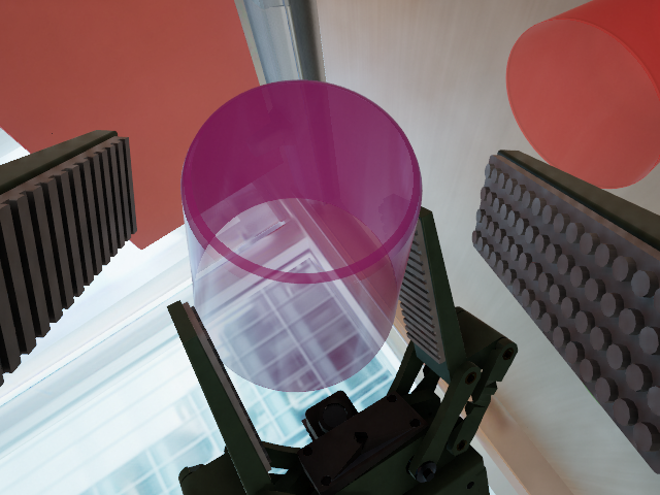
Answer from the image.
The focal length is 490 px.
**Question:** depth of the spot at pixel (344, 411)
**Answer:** 24.6 centimeters

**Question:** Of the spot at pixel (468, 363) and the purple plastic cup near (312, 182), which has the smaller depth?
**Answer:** the purple plastic cup near (312, 182)

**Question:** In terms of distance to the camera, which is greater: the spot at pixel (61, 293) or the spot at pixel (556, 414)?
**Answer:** the spot at pixel (556, 414)

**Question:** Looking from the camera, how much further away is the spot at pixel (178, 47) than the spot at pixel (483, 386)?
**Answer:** 38.5 centimeters

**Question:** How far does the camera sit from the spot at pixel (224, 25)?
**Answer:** 61.1 centimeters

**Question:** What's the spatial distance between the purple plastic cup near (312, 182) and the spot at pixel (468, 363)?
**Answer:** 12.6 centimeters

